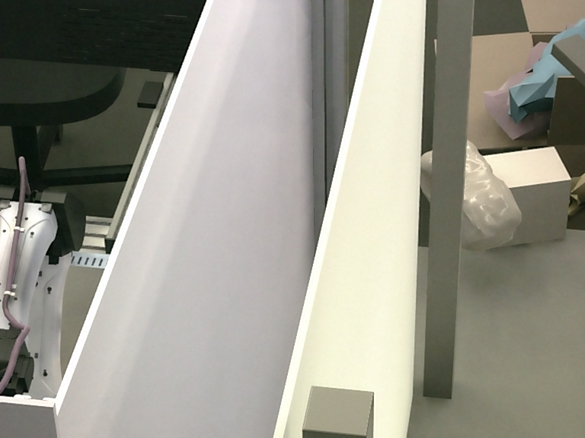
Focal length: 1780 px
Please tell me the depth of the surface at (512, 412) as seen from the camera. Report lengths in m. 2.44
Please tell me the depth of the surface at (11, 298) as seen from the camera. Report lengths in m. 2.07
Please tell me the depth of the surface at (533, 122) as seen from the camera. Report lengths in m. 3.64
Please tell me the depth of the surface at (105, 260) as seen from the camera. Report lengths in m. 2.71
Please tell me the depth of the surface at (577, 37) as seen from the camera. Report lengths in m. 2.74
